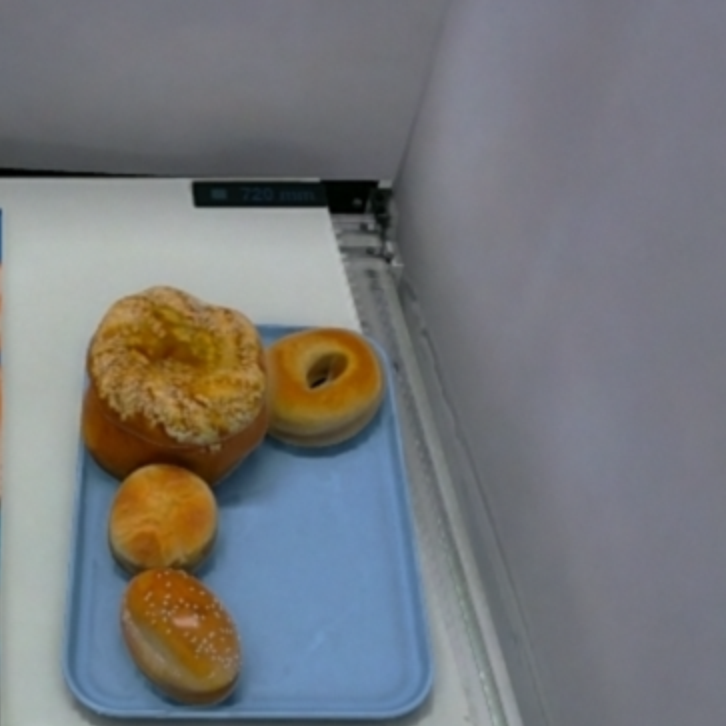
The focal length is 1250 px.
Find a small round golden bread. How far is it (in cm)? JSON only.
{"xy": [159, 527], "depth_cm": 76.0}
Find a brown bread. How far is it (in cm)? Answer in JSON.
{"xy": [171, 409], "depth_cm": 76.9}
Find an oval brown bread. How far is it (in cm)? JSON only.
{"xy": [191, 631], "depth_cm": 70.9}
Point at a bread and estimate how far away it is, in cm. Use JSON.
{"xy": [357, 377], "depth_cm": 88.4}
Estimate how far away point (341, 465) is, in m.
0.865
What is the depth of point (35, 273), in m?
0.957
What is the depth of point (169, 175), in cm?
106.8
